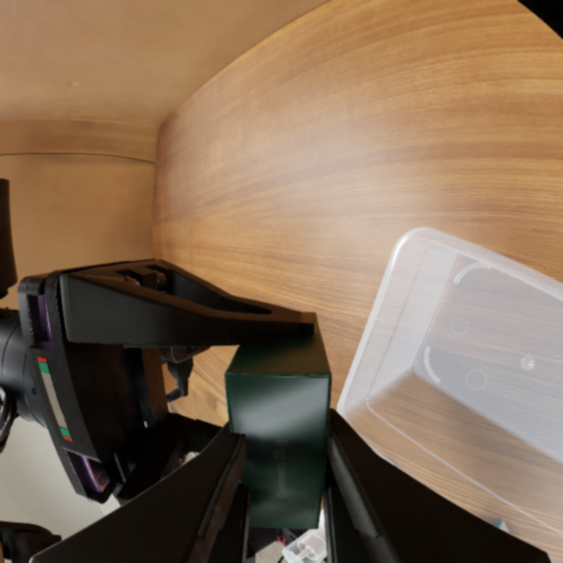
- By how much does the camera's distance to the surface at (187,137) exceed its distance to the surface at (456,19)? (in cm) Roughly is fine.
- 37 cm
- By how much does the camera's distance to the surface at (294,5) exceed its distance to the surface at (78,435)? (in cm) Roughly is fine.
- 16 cm
- By how much does the camera's distance to the surface at (373,297) exceed its distance to the surface at (2,374)? (in cm) Roughly is fine.
- 17 cm
- I'd like the distance from the camera to the surface at (183,321). (in cm) Roughly is fine.
- 8 cm
